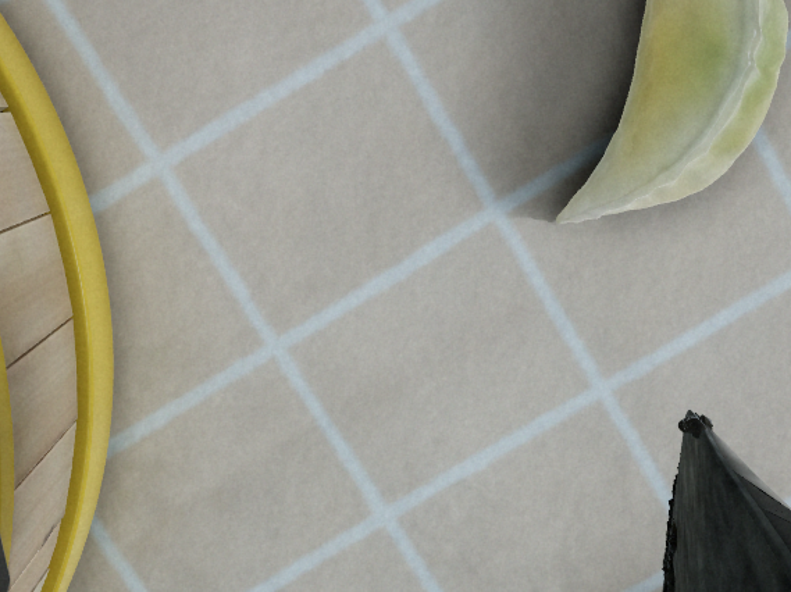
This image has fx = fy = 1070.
Q: State the distance between the gripper fingertips and the green dumpling located at x=716, y=99.
A: 0.092 meters
Q: How much higher or lower than the tool line is the point at x=123, y=542, as seen by the wrist camera?
A: down: 0.068 meters
Q: Along the line the hand is pointing, how far ahead of the fingertips does the point at x=652, y=460 lie?
A: 0.076 meters
